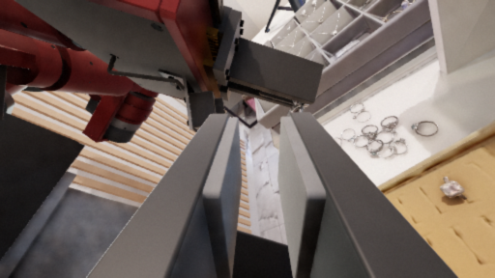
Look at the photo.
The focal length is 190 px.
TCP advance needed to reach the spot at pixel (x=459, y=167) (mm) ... 72
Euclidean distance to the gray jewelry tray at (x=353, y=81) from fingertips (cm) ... 30
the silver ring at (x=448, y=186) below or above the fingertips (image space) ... below
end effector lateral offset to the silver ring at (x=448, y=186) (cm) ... 15 to the right
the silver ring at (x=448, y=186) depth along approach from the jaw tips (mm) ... 59
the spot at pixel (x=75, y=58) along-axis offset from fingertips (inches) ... 7
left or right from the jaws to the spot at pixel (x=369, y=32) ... right
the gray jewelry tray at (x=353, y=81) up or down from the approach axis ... down
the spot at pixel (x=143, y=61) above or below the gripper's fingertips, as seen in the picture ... above
